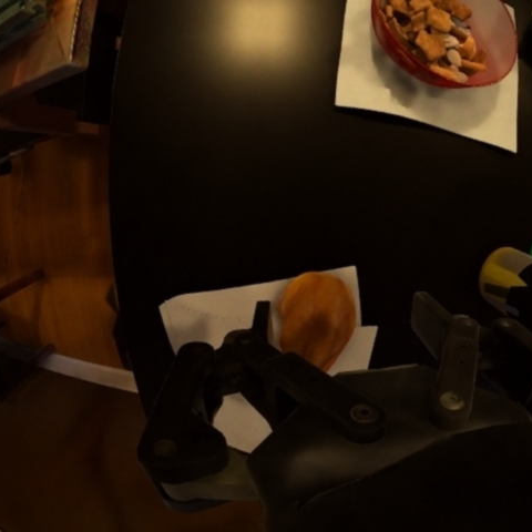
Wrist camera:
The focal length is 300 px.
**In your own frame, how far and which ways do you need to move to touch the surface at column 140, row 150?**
left 15.0 cm; up 9.9 cm; forward 7.8 cm

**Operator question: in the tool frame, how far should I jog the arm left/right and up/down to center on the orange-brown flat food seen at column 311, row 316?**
left 1.2 cm; down 3.4 cm

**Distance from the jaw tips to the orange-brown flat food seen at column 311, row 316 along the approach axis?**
5.5 cm

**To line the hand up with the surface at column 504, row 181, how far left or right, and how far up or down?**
right 16.4 cm; up 8.0 cm

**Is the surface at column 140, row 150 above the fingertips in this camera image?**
yep

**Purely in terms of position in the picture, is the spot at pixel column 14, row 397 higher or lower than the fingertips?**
lower

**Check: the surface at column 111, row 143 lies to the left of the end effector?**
yep

